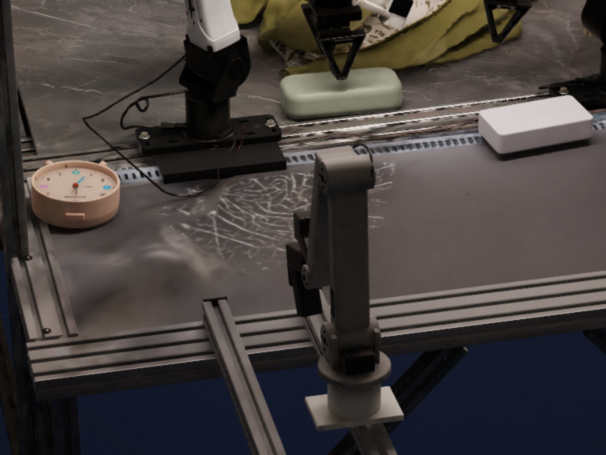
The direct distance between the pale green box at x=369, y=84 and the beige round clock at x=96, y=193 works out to 48 cm.
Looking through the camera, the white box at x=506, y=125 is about 339 cm away.
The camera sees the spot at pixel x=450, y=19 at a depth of 369 cm.
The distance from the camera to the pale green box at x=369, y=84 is 352 cm.
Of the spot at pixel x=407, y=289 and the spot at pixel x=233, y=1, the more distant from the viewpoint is the spot at pixel x=233, y=1.
